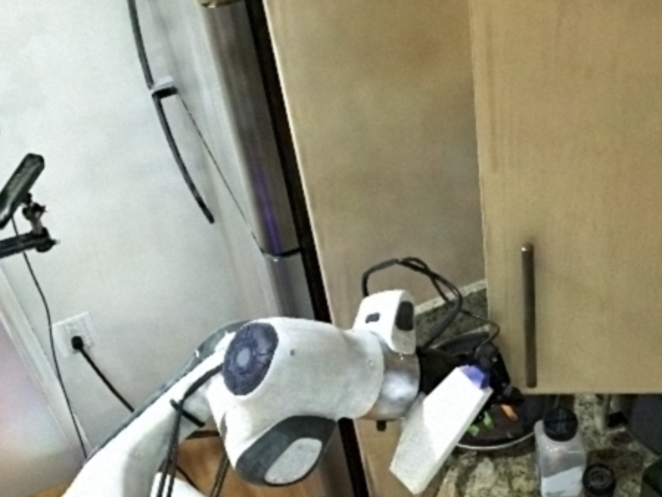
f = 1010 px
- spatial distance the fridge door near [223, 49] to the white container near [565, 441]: 0.8 m.
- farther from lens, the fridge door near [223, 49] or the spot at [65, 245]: The spot at [65, 245].
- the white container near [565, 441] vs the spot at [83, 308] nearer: The white container near [565, 441].
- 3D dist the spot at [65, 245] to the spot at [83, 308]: 0.2 m.
